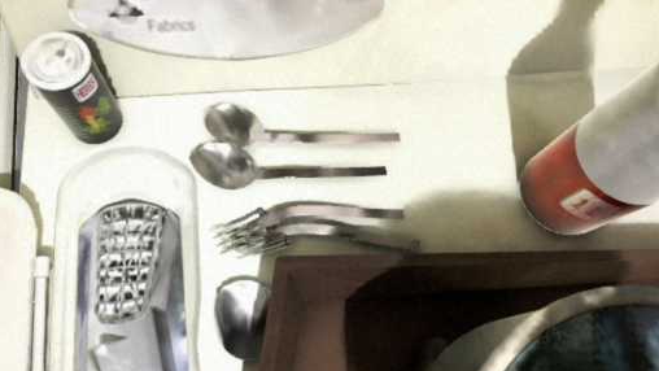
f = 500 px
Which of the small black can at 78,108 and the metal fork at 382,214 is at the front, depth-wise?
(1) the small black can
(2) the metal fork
1
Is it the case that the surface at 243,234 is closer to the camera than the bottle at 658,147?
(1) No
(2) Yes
1
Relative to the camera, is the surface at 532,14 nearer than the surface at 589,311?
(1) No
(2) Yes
1
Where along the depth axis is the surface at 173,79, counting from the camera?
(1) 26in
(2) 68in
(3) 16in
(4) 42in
3
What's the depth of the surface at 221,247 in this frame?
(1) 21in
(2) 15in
2
